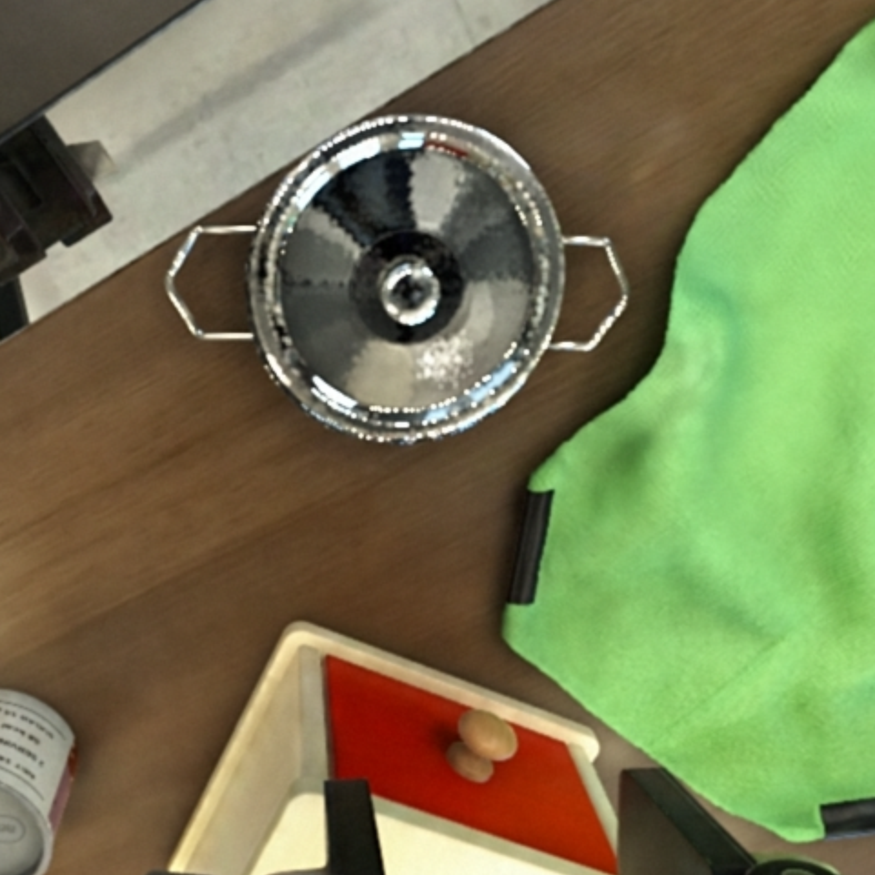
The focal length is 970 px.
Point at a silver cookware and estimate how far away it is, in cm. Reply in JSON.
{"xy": [368, 319], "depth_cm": 30.8}
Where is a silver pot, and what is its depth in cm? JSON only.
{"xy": [259, 346], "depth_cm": 31.2}
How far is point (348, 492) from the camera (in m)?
0.369
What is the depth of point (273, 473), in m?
0.365
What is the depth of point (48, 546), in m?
0.375
